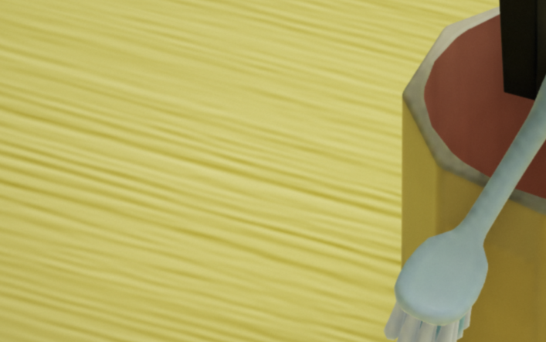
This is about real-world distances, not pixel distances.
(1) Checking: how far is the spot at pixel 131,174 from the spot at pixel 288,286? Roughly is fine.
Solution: ~2 inches
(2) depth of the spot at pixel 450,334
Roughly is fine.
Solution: ~21 inches
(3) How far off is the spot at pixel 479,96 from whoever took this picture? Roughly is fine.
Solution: ~25 inches
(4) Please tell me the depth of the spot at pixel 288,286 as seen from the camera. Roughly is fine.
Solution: ~28 inches
